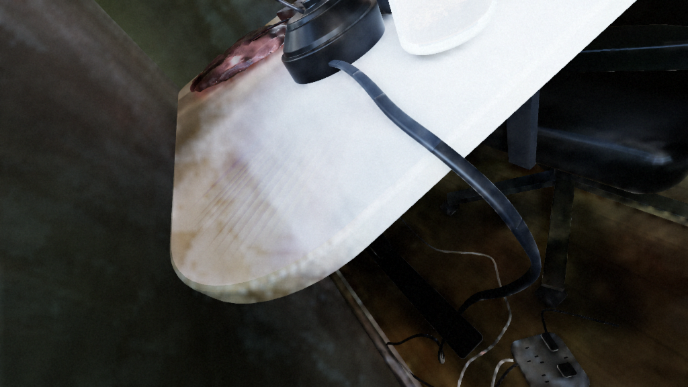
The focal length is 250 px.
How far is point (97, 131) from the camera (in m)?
0.265
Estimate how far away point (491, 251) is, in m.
0.758
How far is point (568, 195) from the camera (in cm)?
65.2
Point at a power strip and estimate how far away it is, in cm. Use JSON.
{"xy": [538, 365], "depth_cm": 53.8}
